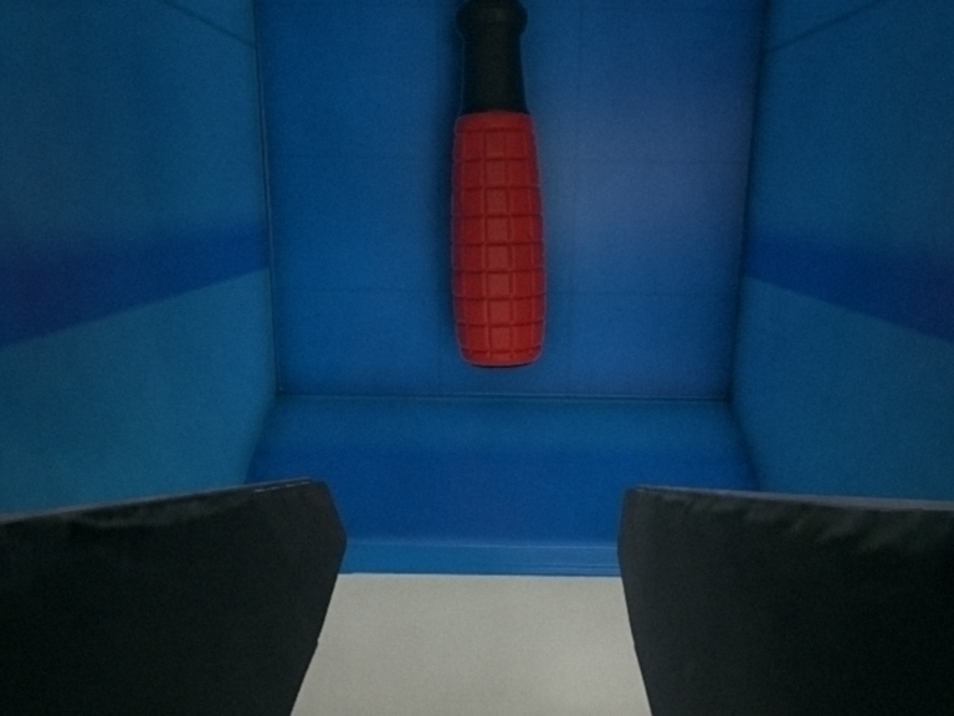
**Question:** How far forward must the end effector still travel before its fingertips come level with the point at (547,308)? Report lengths in inches.
**Answer:** 3.7 inches from the fingertips.

**Question:** Quick check: fingertips to the screwdriver, along the approach axis, how far? Report lengths in inches.
**Answer:** The screwdriver is 3.2 inches ahead.

**Question:** how far in front of the tool tip is the point at (126,44), along the approach
Report lengths in inches.
**Answer:** Looks like 2.3 inches.

**Question:** Report the distance the point at (860,110) lies ahead of the fingertips along the gripper's heading. Report lengths in inches.
**Answer:** That'd be 2.5 inches.

**Question:** If I wanted my jaws lined up with the point at (126,44), how far would I slide sideways? Report lengths in inches.
**Answer:** For the point at (126,44): 2.3 inches to the left.

